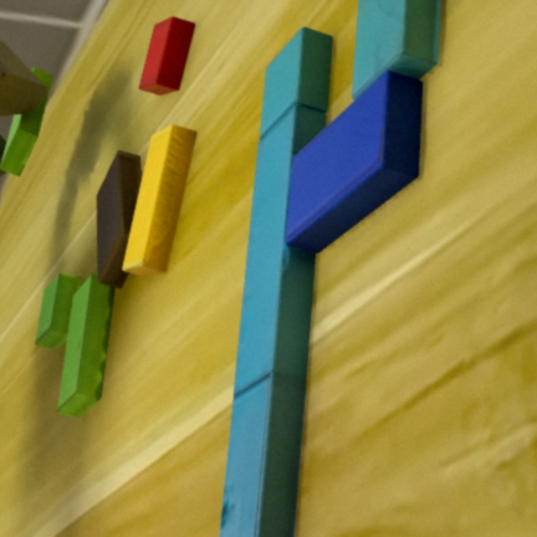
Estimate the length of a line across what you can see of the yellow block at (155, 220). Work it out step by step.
True size ≈ 6.2 cm
Endpoints: (143, 275), (176, 125)
Size in the image = sqrt((176 - 143)^2 + (275 - 125)^2) = 154 px
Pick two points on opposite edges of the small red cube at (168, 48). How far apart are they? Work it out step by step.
True size ≈ 3.6 cm
Endpoints: (157, 94), (176, 17)
Size in the image = sqrt((176 - 157)^2 + (94 - 17)^2) = 79 px
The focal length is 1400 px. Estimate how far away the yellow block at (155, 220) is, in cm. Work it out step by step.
Distance from the camera = focal length * true size / size in the image = 1400 * 6.2 / 154 = 56.4 cm
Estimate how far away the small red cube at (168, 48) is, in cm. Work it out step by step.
Distance from the camera = focal length * true size / size in the image = 1400 * 3.6 / 79 = 63.8 cm
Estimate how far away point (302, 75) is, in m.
0.44
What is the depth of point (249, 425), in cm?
40.4
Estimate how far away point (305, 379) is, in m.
0.40
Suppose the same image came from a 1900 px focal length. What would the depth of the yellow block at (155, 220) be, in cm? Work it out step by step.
Distance from the camera = focal length * true size / size in the image = 1900 * 6.2 / 154 = 76.5 cm
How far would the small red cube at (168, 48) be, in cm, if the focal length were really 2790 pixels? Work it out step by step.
Distance from the camera = focal length * true size / size in the image = 2790 * 3.6 / 79 = 127.1 cm
